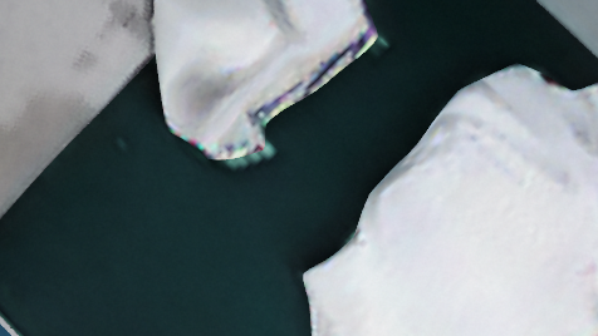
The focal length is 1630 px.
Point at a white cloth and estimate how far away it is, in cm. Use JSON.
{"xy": [485, 307], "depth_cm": 79.7}
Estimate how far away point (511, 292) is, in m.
0.796
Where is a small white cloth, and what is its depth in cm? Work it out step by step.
Position in the image: (251, 39)
Opposite edges: (155, 60), (375, 28)
Apparent size = √((375 − 155)² + (60 − 28)²) = 222 px
Physical size ≈ 11.2 cm
Distance from the camera = focal length × physical size / apparent size = 1630 × 11.2 / 222 = 82.2 cm
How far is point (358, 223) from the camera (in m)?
0.814
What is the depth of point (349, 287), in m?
0.810
